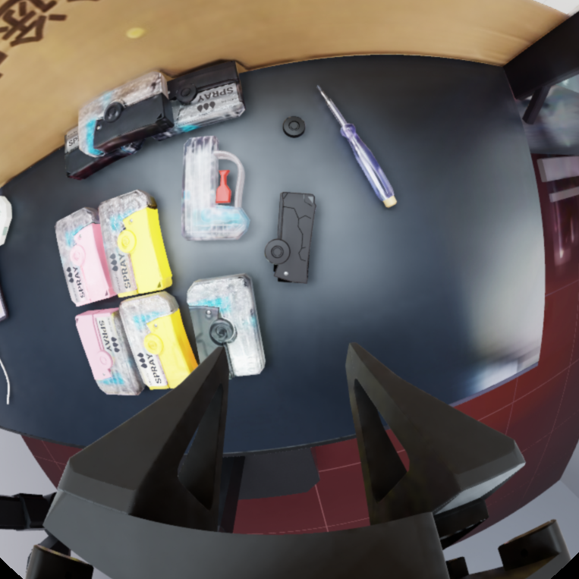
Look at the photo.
Query: Camera-to-spot at pixel (7, 165) range?
Result: 17.9 cm
Query: Can you tell me which is farther away, the yellow grey block at (139, 274) or the spot at pixel (145, 439)?
Result: The yellow grey block at (139, 274)
Query: Based on this photo, what's the distance between the spot at pixel (105, 53) and the yellow grey block at (139, 274)?
Result: 18.7 cm
Query: Now determine: the spot at pixel (447, 454) or the spot at pixel (105, 53), which is farther from the camera?
Result: The spot at pixel (105, 53)
Query: The spot at pixel (48, 105) is how far from the camera?
Result: 13.7 cm
Query: What's the camera's distance to the spot at pixel (286, 193)?
Result: 21.1 cm
Query: Tell me the distance between the spot at pixel (7, 165) and the spot at pixel (48, 105).
Result: 12.7 cm
